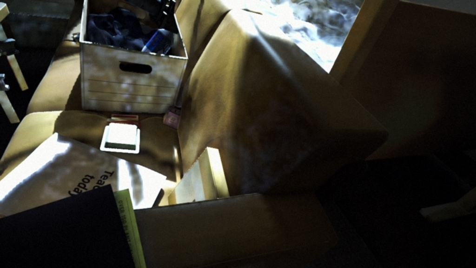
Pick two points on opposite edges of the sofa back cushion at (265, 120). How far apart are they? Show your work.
Actual size ~ 31.8 cm
Opposite edges: (222, 168), (318, 64)
Size in pixels = sqrt((318 - 222)**2 + (168 - 64)**2) = 142 px
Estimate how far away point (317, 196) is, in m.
0.489
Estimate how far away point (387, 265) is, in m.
1.165
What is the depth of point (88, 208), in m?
0.319
